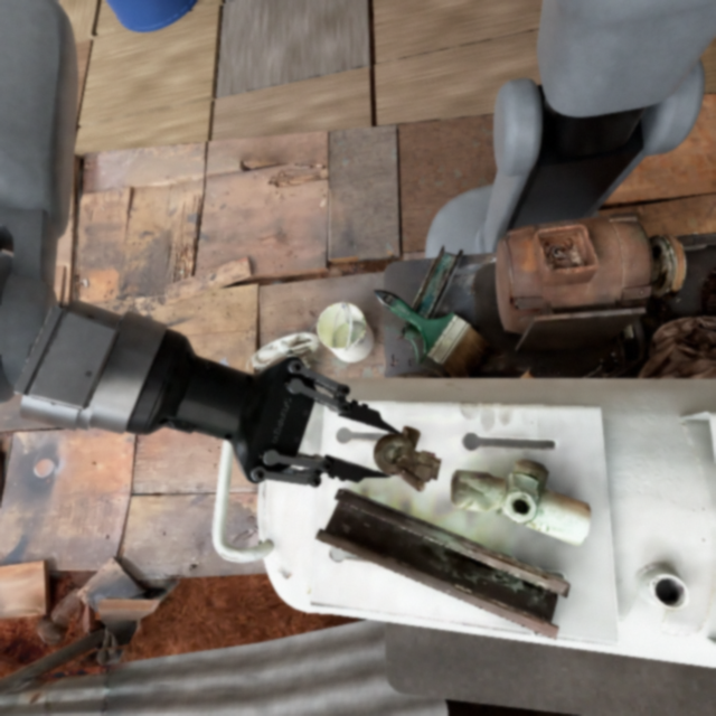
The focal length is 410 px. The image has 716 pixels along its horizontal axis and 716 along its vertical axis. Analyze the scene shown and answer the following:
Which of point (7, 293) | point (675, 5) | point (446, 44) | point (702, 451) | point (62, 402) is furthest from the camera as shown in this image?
point (446, 44)

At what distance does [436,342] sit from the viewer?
0.75 meters

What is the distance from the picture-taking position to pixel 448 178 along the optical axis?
1697 mm

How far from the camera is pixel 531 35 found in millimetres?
1793

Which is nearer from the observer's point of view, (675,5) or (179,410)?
(179,410)

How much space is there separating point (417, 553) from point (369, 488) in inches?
2.72

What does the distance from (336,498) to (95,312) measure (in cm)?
24.0

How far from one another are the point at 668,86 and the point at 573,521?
0.56 meters

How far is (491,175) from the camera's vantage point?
5.447 ft

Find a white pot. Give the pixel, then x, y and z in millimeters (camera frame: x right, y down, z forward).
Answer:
(338,335), at (-76, -89, 1602)

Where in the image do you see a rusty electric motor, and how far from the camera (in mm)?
[567, 289], 600 mm

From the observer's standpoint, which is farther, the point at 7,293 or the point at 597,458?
the point at 597,458

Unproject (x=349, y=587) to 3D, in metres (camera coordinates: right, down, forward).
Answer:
(-0.008, 0.208, 0.372)

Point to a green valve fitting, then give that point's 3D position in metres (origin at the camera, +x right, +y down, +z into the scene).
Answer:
(526,487), at (0.135, 0.104, 0.331)

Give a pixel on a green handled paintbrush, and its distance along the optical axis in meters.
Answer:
(450,350), 0.747 meters

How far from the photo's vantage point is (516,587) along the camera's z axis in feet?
1.11

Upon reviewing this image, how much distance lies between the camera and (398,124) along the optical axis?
181.1cm

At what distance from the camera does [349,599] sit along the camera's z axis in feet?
1.21

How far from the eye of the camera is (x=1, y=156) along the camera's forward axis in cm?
22.3

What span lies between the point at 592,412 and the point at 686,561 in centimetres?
13.5

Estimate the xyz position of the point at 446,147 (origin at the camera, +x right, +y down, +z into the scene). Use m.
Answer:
(0.374, -0.887, 1.734)
